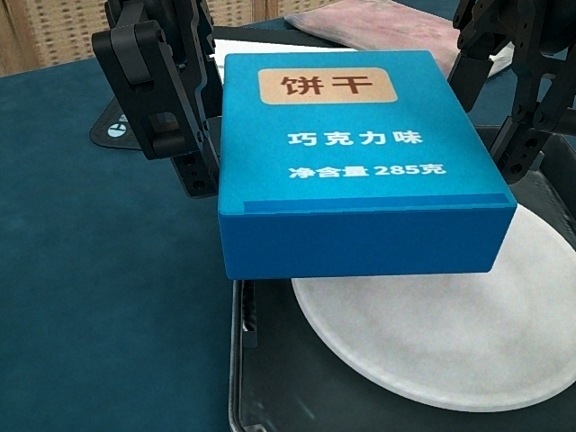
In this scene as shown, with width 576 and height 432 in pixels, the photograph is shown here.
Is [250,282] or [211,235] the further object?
[211,235]

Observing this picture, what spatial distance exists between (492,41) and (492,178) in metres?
0.11

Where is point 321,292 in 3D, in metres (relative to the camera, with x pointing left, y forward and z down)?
(-0.022, 0.334, 0.050)

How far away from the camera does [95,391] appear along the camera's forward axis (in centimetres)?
29.8

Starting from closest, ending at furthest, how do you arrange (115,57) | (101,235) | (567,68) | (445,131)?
(115,57)
(567,68)
(445,131)
(101,235)

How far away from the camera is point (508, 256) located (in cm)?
37.9

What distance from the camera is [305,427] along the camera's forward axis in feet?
0.93

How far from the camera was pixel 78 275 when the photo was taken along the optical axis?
0.36 m

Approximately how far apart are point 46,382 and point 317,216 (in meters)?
0.20

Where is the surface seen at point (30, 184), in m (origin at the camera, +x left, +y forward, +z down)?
(0.222, 0.435, -0.028)

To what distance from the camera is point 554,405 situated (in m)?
0.30

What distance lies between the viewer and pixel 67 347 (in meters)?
0.32

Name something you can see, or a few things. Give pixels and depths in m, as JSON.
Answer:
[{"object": "blue cookie box", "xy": [303, 124], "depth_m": 0.286}]

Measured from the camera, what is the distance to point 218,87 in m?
0.32

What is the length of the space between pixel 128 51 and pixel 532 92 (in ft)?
0.60

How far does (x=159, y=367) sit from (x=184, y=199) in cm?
15.9

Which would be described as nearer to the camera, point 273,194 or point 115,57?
point 115,57

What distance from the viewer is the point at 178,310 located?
34.2 centimetres
